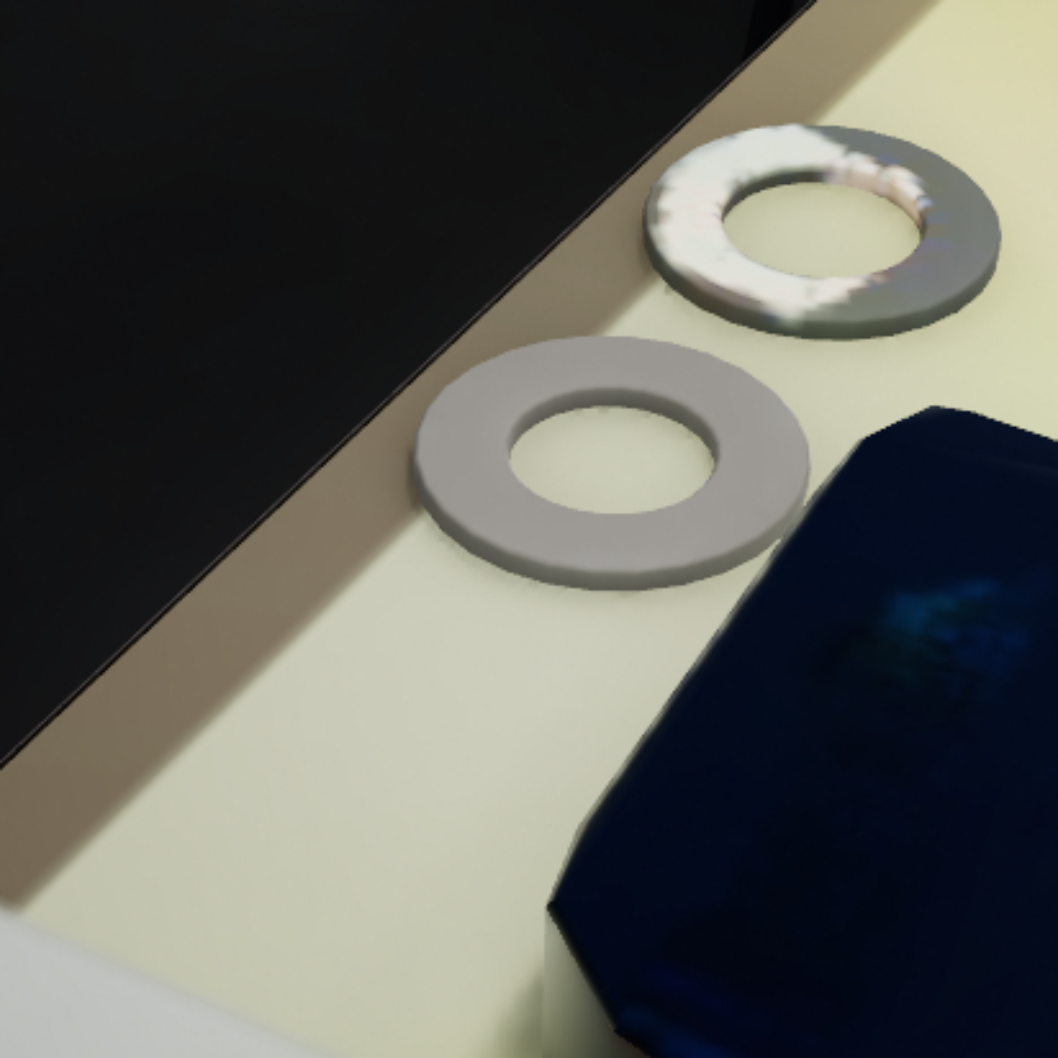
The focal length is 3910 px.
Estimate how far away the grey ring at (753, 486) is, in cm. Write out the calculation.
Real size ≈ 5.8 cm
Edge pixels: (414, 463), (810, 463)
Size in pixels = 810 - 414 = 396 px
Depth = focal length × real size / size in pixels = 3910 × 5.8 / 396 = 57.3 cm
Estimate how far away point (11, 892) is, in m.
0.501
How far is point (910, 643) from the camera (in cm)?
50.0
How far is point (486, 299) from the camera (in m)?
1.926
